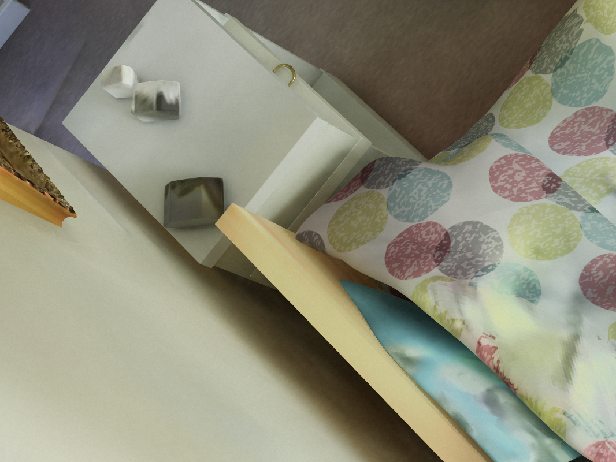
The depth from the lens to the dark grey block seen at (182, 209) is 429 centimetres.
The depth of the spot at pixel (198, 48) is 442 centimetres.
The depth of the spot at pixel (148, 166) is 441 centimetres.
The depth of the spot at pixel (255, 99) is 433 centimetres.
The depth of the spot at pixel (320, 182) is 443 centimetres.
